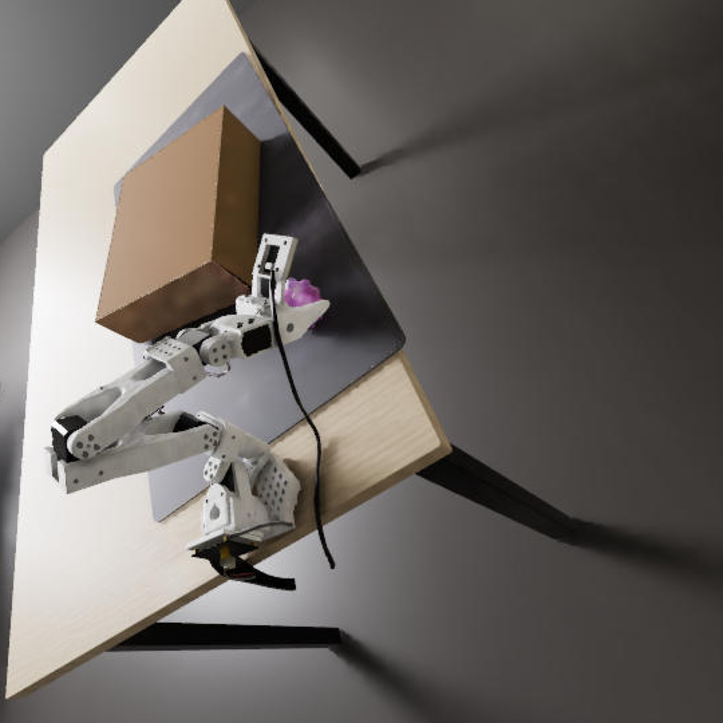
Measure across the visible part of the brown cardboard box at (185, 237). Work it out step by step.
Physical size: about 34.5 cm
Opposite edges: (167, 331), (211, 112)
Apparent size = sqrt((211 - 167)^2 + (331 - 112)^2) = 223 px
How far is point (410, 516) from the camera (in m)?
1.281
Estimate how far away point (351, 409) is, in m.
0.584
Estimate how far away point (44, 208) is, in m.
1.425
